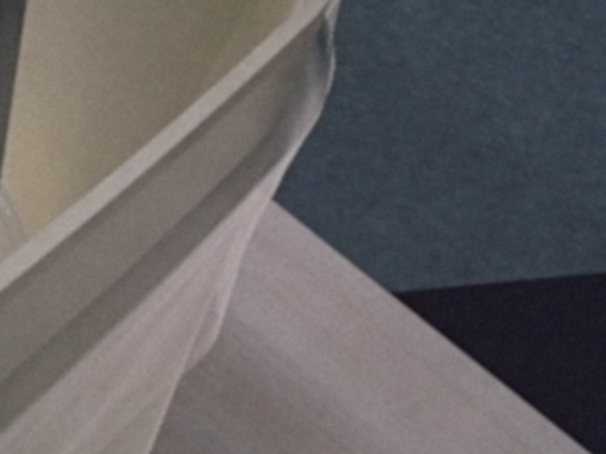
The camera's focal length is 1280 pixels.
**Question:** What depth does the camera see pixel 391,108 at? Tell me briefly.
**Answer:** Measured from the camera, pixel 391,108 is 134 centimeters away.

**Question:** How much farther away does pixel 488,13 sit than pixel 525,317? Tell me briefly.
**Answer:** With pixel 525,317 set to zero depth, pixel 488,13 sits at 76 centimeters.

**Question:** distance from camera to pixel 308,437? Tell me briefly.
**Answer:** The depth of pixel 308,437 is 28 centimeters.

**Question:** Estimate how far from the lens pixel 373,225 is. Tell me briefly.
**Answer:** The estimated depth of pixel 373,225 from the camera is 122 centimeters.

